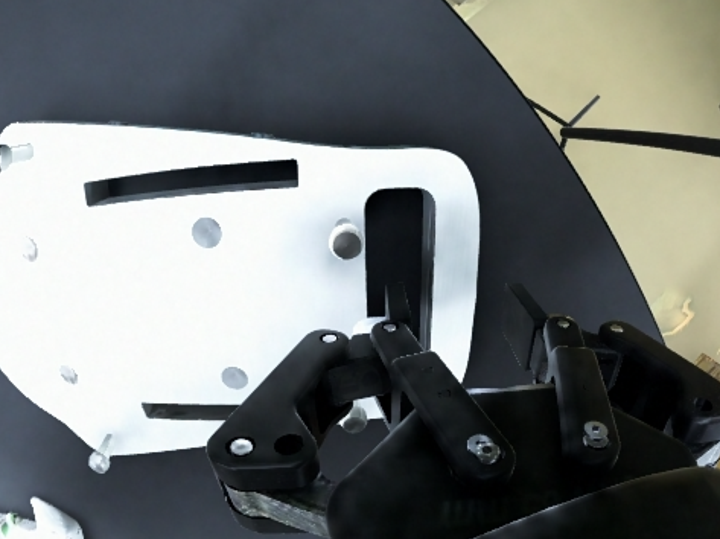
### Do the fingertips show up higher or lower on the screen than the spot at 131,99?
lower

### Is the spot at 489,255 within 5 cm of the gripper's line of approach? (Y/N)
Y

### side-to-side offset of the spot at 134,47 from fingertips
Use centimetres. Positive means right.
-14

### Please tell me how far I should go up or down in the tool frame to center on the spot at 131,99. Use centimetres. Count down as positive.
-9

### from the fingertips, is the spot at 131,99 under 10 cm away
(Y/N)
N

